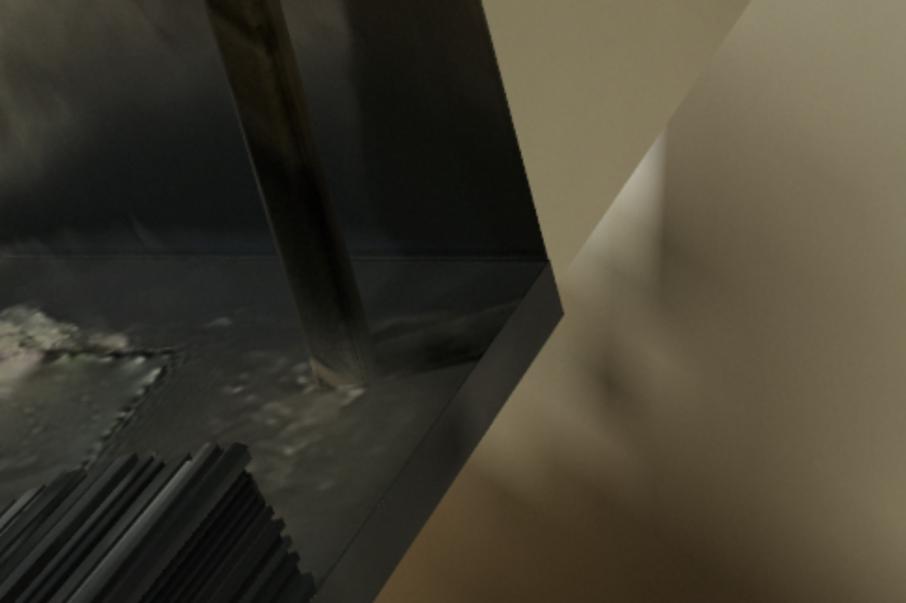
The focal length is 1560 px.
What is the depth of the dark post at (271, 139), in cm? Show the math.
Actual size ~ 6.9 cm
Opposite edges: (246, 147), (313, 128)
Size in pixels = sqrt((313 - 246)**2 + (147 - 128)**2) = 70 px
Distance from the camera = focal length * actual size / size in pixels = 1560 * 6.9 / 70 = 153.8 cm
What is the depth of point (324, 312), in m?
1.599
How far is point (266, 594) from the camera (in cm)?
132.9
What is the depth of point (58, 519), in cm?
139.9
